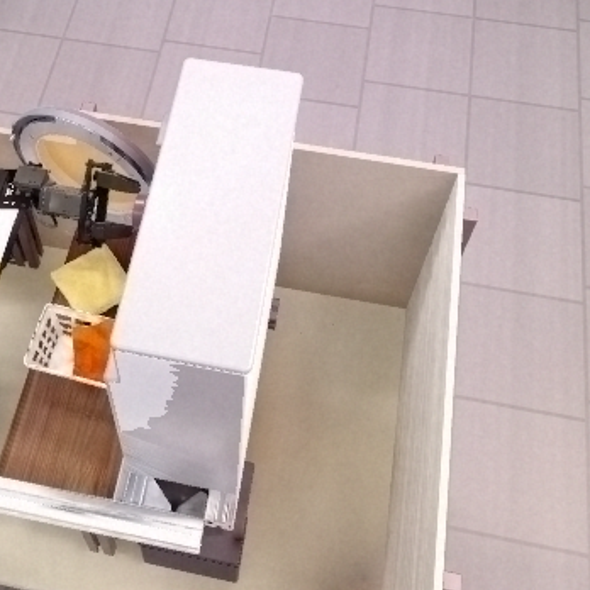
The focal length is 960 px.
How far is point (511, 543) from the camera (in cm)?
209.9
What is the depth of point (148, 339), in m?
0.950
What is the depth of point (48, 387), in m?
1.429
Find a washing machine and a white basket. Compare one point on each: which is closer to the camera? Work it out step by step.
Washing machine: pixel (180, 412), depth: about 106.7 cm
White basket: pixel (63, 351), depth: about 145.8 cm
Depths: 106.7 < 145.8
Closer: washing machine
